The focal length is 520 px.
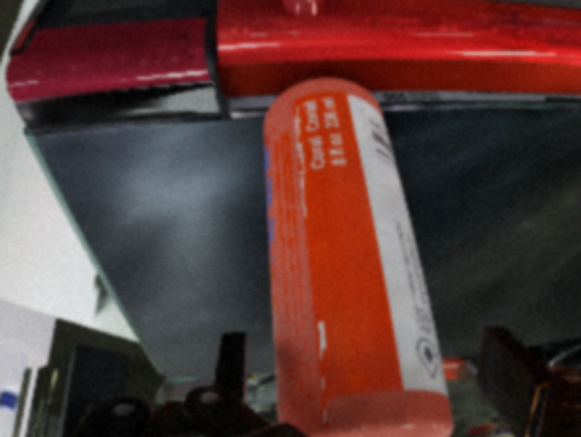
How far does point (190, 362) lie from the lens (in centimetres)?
43.6

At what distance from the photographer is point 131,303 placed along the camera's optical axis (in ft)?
1.13

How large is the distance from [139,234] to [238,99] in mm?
103

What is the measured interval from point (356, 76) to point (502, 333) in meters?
0.12

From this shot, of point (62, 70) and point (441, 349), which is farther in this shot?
point (441, 349)

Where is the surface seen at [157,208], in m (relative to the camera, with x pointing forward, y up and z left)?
(0.264, 0.005, 0.069)

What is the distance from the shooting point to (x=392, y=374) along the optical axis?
0.13m

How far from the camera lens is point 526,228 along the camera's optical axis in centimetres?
30.3

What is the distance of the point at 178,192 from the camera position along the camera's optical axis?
25.6 centimetres

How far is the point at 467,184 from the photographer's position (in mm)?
265

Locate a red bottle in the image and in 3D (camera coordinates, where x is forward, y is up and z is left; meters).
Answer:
(350, 228), at (0.157, -0.003, -0.018)

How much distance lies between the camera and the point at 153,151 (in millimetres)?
231

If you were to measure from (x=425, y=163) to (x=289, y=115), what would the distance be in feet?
0.29

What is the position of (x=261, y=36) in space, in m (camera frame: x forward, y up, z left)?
(0.198, 0.072, 0.011)

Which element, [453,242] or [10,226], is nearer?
[453,242]

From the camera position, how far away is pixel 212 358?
1.413 feet

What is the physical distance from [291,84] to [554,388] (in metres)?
0.15

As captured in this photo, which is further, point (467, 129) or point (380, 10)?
point (467, 129)
